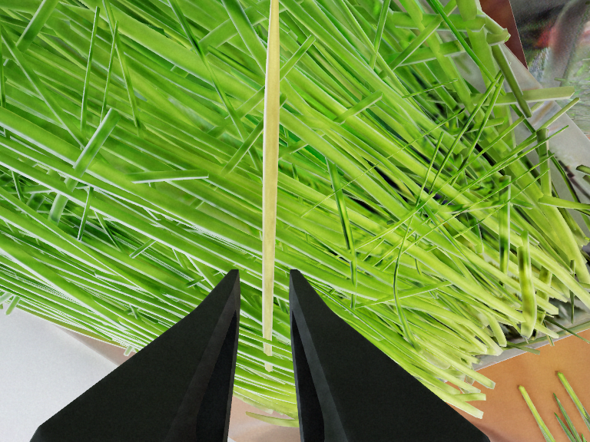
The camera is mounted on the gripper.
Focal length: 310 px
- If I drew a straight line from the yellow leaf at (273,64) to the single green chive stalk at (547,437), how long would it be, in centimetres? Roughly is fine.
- Estimated: 47cm.
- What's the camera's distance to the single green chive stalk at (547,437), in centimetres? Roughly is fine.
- It's 36cm away.
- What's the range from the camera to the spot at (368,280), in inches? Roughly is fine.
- Roughly 5in.
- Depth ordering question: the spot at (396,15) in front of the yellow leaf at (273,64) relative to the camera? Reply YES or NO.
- NO
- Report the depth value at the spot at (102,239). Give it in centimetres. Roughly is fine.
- Its depth is about 12cm.
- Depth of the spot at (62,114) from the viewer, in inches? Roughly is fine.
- 3in from the camera.
